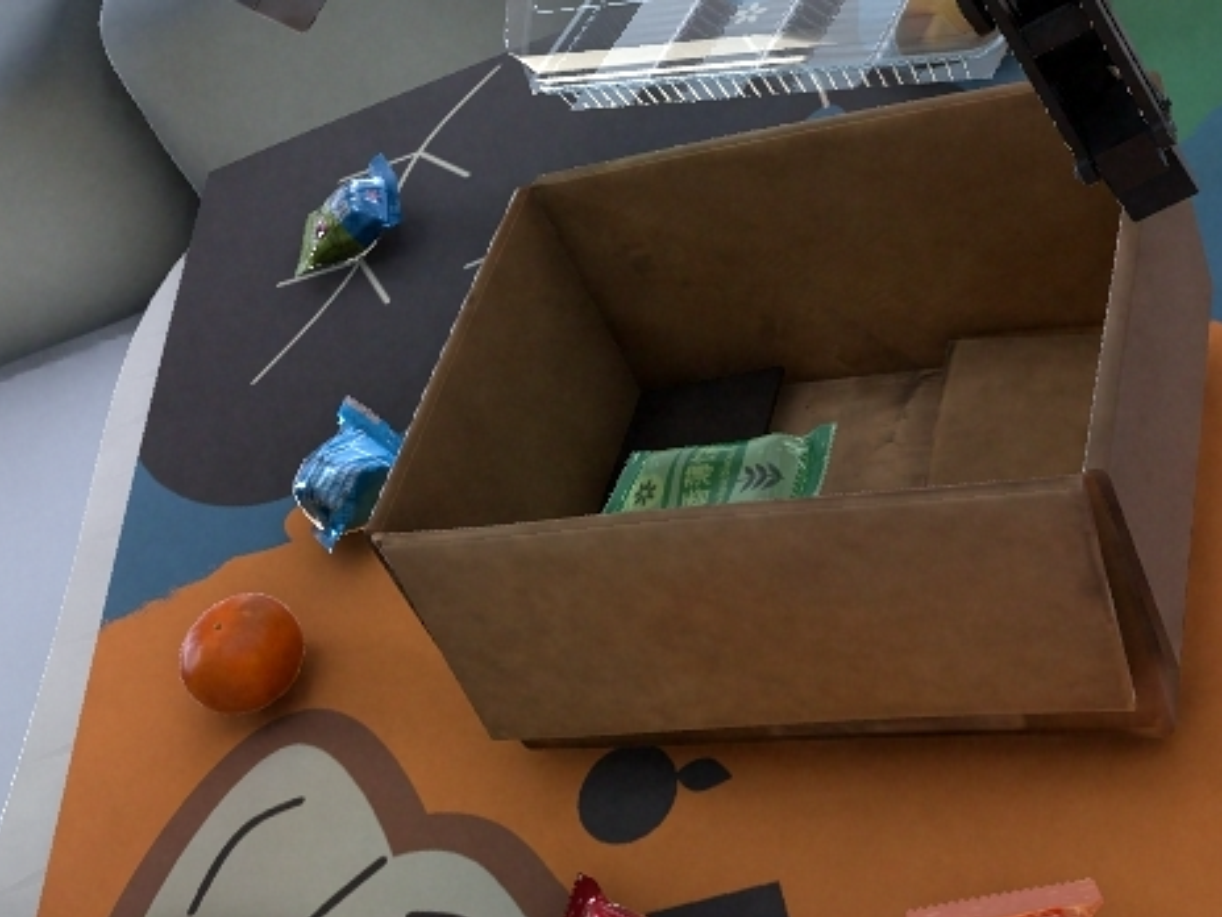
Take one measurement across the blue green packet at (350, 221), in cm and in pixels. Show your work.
Physical size: about 5.6 cm
Edge pixels: (297, 268), (397, 181)
Size in pixels = sqrt((397 - 297)^2 + (268 - 181)^2) = 133 px
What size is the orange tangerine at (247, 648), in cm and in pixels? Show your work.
Physical size: about 4.1 cm
Edge pixels: (196, 700), (288, 608)
Size in pixels = sqrt((288 - 196)^2 + (700 - 608)^2) = 130 px
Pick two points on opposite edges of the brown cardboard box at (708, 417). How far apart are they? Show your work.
Physical size: about 21.0 cm
Edge pixels: (411, 424), (1203, 407)
Size in pixels = sqrt((1203 - 411)^2 + (424 - 407)^2) = 792 px
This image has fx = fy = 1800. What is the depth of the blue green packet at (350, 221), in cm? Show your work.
Distance from the camera = focal length * physical size / size in pixels = 1800 * 5.6 / 133 = 75.8 cm
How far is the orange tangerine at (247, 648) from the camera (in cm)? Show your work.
Distance from the camera = focal length * physical size / size in pixels = 1800 * 4.1 / 130 = 56.8 cm
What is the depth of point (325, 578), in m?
0.627
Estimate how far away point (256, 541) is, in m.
0.658
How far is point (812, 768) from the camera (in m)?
0.486
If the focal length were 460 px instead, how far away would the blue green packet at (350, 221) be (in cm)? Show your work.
Distance from the camera = focal length * physical size / size in pixels = 460 * 5.6 / 133 = 19.4 cm
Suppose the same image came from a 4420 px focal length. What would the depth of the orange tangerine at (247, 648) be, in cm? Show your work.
Distance from the camera = focal length * physical size / size in pixels = 4420 * 4.1 / 130 = 139.4 cm
